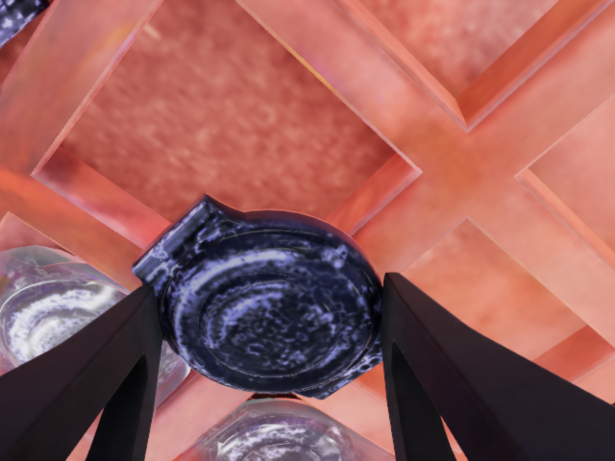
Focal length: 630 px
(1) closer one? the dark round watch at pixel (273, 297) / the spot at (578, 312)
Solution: the dark round watch at pixel (273, 297)
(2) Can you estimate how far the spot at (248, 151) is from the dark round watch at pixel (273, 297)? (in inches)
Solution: about 1.7 inches
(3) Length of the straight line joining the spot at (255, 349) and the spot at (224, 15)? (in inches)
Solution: about 2.8 inches
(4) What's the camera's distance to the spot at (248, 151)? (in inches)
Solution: about 5.9 inches
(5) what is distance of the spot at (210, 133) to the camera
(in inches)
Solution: about 5.8 inches
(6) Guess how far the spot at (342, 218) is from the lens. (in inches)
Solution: about 6.1 inches
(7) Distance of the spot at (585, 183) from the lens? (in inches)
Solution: about 6.2 inches
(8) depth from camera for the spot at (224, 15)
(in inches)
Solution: about 5.2 inches
